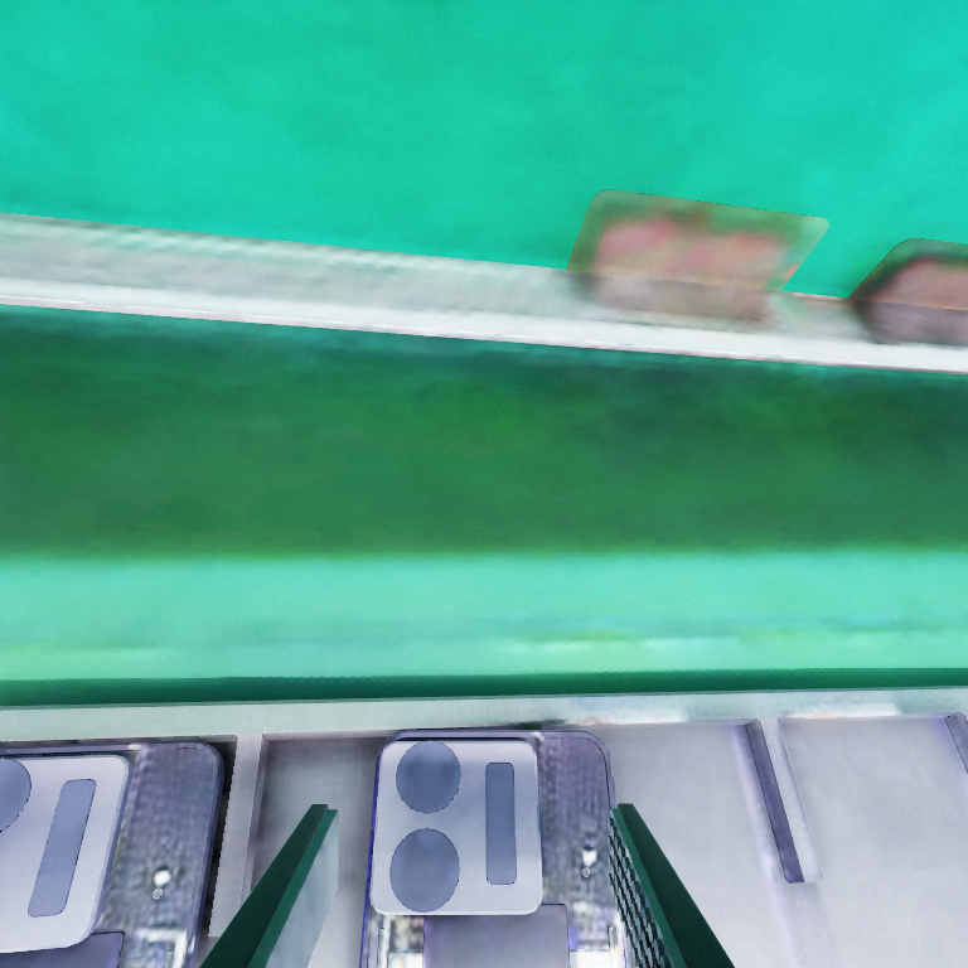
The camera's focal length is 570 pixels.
end effector line-up move for pixel (760, 61) - right: 0.13 m, up: 0.30 m
sideways move to pixel (824, 758) - right: 0.14 m
pixel (824, 758) distance to camera - 0.22 m
